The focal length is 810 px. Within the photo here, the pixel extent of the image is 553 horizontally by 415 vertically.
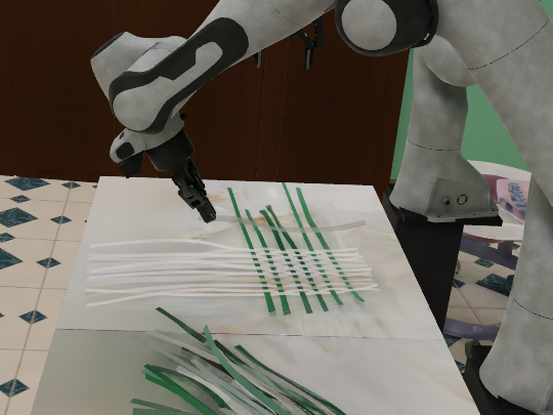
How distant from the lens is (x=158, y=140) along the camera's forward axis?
1300mm

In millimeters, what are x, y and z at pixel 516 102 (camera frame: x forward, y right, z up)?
(974, 283, 123)

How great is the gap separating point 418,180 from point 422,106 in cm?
15.3

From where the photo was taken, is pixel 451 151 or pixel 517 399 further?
pixel 451 151

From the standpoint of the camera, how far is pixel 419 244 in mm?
1704

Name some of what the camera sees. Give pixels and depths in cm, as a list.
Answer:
- long green strip (312, 409): 106.0 cm
- translucent plastic strip (290, 230): 142.9 cm
- translucent grey strip (215, 371): 113.0 cm

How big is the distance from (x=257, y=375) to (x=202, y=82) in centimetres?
40.8

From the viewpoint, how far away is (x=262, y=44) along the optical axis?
3.564 feet

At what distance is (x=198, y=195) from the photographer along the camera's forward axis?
4.406ft

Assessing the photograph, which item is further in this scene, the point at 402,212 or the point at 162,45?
the point at 402,212

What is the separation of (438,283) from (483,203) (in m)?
0.195

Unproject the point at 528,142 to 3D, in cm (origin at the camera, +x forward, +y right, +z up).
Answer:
(98.8, 30.1, 7.7)

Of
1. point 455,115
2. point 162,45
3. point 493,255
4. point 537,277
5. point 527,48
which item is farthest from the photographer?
point 493,255

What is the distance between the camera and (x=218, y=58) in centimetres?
108.2

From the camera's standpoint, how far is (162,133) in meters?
1.297

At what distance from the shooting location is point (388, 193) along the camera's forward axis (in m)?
1.794

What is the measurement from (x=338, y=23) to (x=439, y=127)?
0.696m

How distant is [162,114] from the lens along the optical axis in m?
1.155
